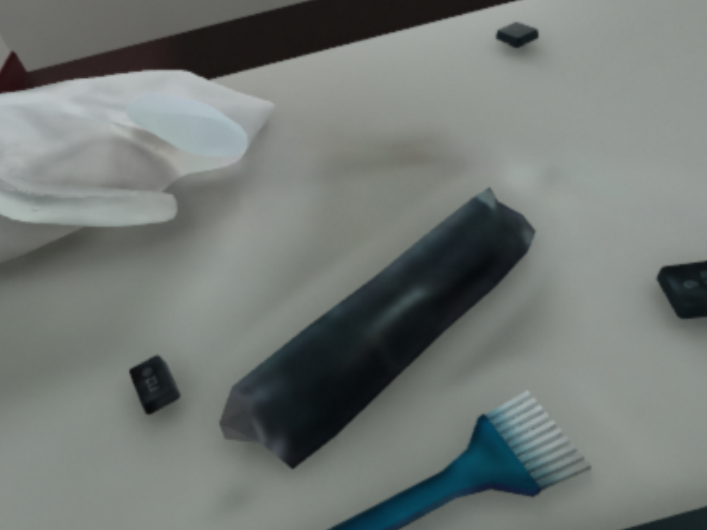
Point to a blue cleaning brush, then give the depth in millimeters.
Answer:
(467, 472), 133 millimeters

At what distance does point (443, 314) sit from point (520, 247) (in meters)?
0.04

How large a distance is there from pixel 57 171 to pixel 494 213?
0.15 metres

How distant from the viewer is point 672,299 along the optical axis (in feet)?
0.51

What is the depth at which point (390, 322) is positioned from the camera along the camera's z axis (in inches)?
6.32

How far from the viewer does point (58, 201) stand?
0.21m

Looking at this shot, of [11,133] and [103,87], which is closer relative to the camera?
[11,133]

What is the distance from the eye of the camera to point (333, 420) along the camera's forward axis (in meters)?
0.15

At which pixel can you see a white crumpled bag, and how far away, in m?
(164, 116), 0.198 m

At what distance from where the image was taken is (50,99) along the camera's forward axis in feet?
0.80

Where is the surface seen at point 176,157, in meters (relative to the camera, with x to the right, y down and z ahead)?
(-0.069, -0.042, 0.230)

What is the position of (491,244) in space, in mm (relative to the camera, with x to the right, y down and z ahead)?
(42, -6, 179)

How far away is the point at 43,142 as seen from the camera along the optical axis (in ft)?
0.73

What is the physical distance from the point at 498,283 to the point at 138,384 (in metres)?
0.11

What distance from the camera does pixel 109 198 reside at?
21.2cm

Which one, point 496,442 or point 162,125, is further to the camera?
point 162,125

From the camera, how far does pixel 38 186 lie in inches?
7.98

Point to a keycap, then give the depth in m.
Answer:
(527, 34), 0.281 m

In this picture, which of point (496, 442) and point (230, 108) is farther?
point (230, 108)

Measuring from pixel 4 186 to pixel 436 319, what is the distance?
6.08 inches
